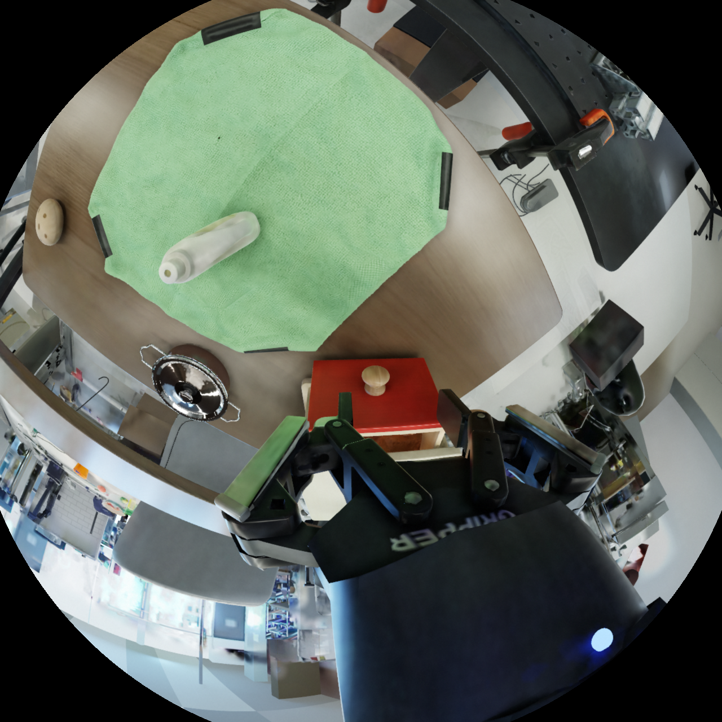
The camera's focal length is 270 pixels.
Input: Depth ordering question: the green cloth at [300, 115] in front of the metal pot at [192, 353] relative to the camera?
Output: yes
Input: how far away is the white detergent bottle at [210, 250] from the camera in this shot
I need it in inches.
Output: 5.1 inches
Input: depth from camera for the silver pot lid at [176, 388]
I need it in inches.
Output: 9.9 inches
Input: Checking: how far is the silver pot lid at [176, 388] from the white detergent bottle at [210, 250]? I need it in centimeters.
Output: 19.5 centimeters
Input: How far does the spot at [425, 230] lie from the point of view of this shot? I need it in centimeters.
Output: 20.1 centimeters
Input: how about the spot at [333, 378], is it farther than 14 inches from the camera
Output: no
